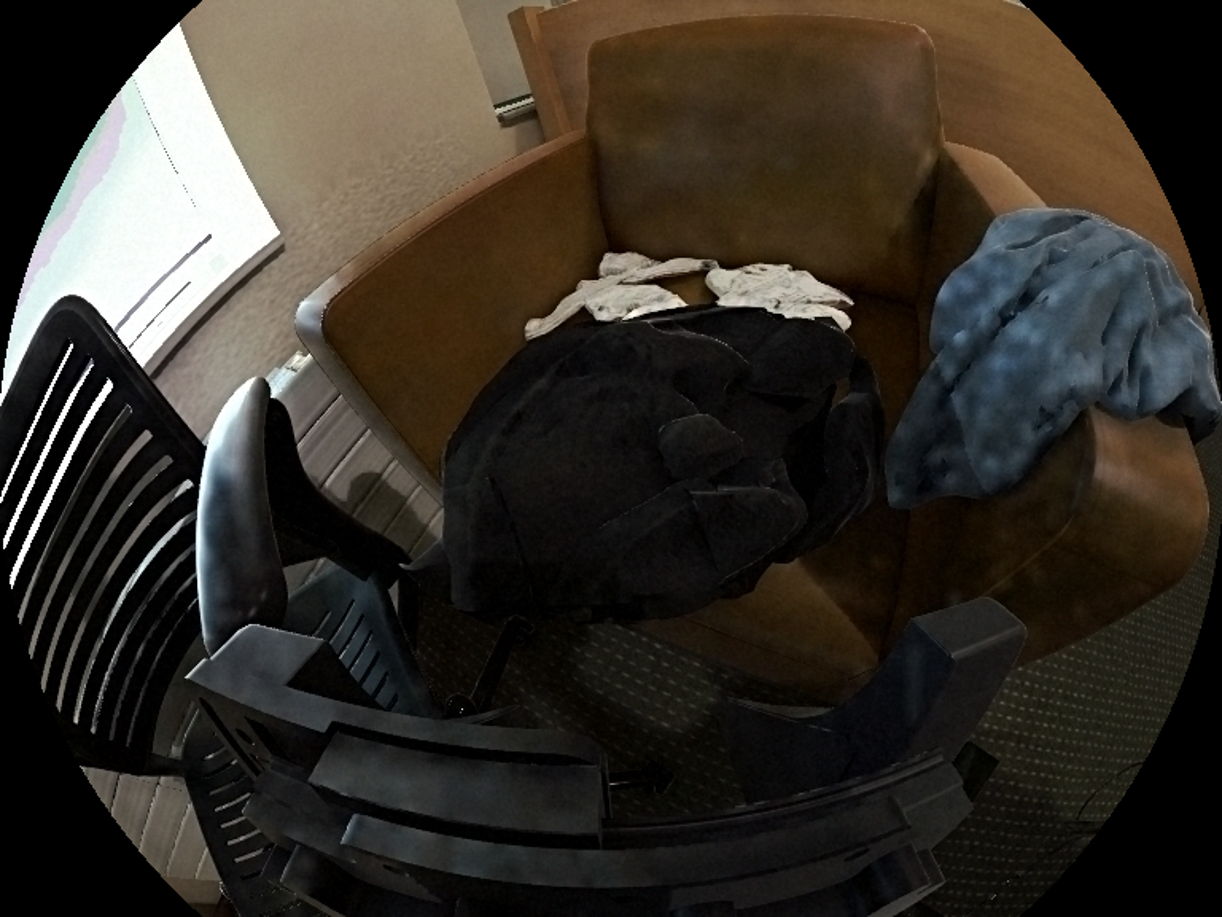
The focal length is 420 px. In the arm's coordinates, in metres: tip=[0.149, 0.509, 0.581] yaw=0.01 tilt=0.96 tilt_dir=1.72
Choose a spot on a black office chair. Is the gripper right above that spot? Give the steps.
Black office chair: pixel (260, 497)
Spot straight below the gripper: (692, 729)
Offset right in the picture ≈ -0.140 m
Offset up in the picture ≈ 0.067 m
Picture right, in the arm's axes = (cos(yaw), sin(yaw)) = (cos(0.01), sin(0.01)) = (1.000, 0.010)
Picture up, in the arm's axes = (-sin(yaw), cos(yaw)) = (-0.010, 1.000)
Move = offset right * picture right + offset up * picture up = -0.140 * (1.000, 0.010) + 0.067 * (-0.010, 1.000) = (-0.141, 0.066) m
New position = tip + move = (0.149, 0.509) + (-0.141, 0.066) = (0.008, 0.575) m
Distance to move = sqrt((-0.141)^2 + 0.066^2) = 0.156 m
Lined up (within 0.02 m)? 0.156 >= 0.02, so no
